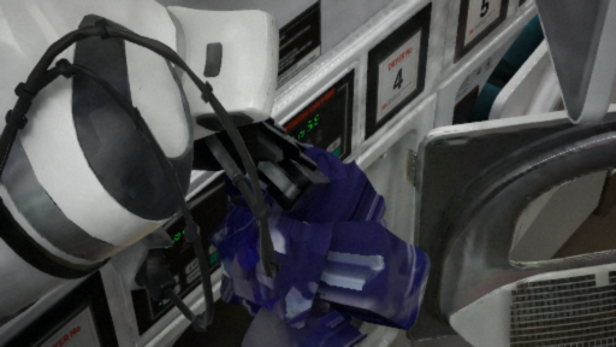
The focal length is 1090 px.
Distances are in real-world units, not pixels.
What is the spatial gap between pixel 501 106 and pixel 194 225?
0.943 m

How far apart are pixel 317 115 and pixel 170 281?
534 mm

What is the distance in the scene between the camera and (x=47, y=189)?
0.518 metres

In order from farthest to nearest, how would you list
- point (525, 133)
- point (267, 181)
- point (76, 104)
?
point (525, 133)
point (267, 181)
point (76, 104)

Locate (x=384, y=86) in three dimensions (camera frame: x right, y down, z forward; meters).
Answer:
(0.088, -0.100, 1.249)

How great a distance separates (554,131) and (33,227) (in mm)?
986

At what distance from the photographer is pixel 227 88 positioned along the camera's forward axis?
0.621 meters

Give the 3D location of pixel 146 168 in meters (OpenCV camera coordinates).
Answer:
(-0.078, -0.003, 0.523)

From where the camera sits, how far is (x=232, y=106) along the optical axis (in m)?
0.617

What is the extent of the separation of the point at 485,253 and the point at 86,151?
1.138m

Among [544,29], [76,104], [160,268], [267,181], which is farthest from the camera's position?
[267,181]

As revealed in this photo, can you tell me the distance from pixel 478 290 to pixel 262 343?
0.883 metres

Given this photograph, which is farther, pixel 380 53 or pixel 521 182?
pixel 521 182

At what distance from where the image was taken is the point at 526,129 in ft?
4.560

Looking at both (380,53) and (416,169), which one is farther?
(416,169)

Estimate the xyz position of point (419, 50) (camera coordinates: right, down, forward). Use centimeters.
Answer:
(13.0, -14.4, 127.4)

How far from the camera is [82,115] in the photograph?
514 millimetres

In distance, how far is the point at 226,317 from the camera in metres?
1.844

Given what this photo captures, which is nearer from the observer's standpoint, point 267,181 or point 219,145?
point 219,145

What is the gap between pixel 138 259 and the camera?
2.147ft

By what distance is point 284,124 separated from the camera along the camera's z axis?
1116 mm

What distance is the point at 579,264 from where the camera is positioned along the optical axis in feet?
5.402

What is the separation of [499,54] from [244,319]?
0.634 metres
